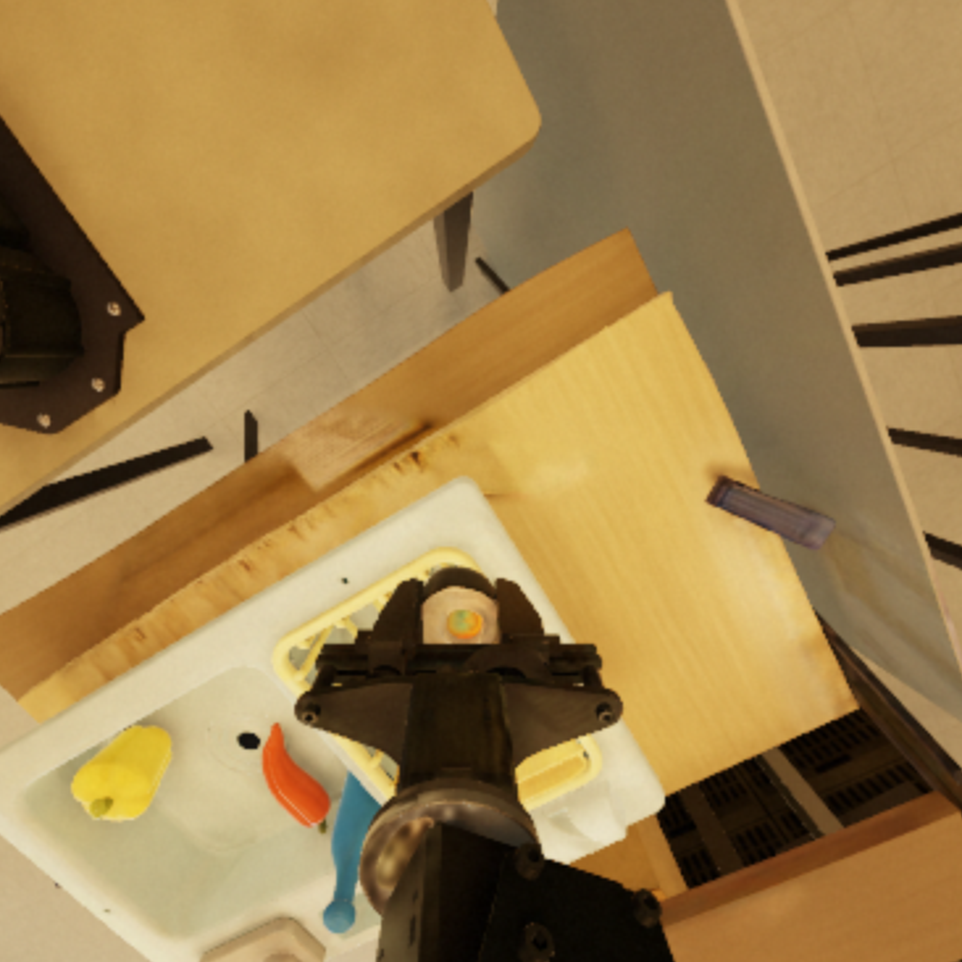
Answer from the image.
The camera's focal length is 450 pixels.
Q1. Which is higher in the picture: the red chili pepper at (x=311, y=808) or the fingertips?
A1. the fingertips

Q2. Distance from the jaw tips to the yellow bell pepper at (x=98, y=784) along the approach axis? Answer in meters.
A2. 0.054 m

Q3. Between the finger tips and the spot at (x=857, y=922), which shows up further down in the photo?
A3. the spot at (x=857, y=922)

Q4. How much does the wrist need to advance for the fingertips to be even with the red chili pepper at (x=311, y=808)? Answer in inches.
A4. 3.0 in

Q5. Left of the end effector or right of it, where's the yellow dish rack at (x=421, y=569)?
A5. left

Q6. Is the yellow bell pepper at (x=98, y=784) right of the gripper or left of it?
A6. left

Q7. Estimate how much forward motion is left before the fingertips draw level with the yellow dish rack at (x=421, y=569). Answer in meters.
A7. 0.038 m

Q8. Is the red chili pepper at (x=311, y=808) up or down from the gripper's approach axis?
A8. down

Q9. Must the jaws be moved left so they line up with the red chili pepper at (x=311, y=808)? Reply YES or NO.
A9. YES

